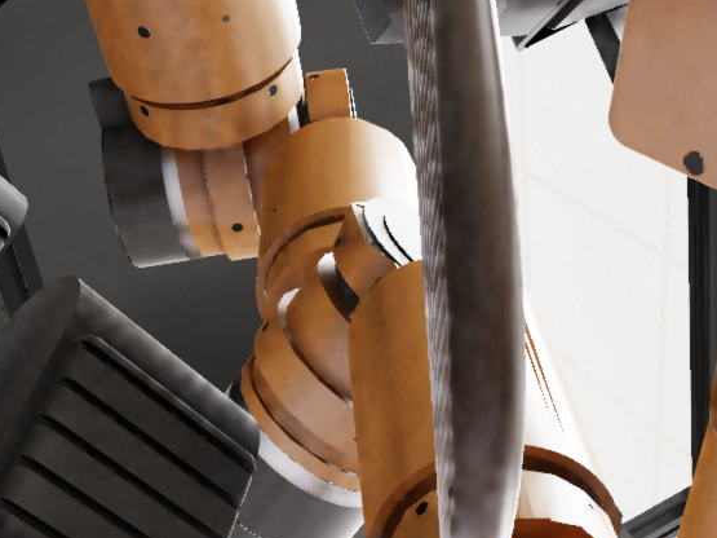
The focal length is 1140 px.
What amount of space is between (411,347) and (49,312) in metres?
0.330

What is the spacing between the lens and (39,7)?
1.232 meters

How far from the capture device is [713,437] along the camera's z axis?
26.4 cm

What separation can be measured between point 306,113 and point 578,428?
46.3cm

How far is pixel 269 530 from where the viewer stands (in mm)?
554

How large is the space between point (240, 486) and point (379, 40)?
0.488 feet

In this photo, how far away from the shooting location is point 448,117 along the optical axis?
83 mm

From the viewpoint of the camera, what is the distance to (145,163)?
0.785 m

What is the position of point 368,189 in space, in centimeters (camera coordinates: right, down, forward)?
(0.6, -4.5, 65.1)

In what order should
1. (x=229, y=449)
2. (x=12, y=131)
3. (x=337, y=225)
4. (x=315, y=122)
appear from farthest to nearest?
(x=12, y=131) > (x=315, y=122) > (x=337, y=225) > (x=229, y=449)

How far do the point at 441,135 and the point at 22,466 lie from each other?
0.040 m

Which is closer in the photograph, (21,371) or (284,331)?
(21,371)

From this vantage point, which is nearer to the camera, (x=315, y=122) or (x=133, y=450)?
(x=133, y=450)

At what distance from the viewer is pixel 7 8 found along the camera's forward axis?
1220 mm

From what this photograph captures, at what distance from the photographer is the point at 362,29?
1.402 metres

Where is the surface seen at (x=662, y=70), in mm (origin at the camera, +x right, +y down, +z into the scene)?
(64, -42, 240)

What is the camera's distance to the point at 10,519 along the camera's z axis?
0.084 m

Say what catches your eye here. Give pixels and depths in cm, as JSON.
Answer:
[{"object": "dark brown comb", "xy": [463, 299], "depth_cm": 8.0}]
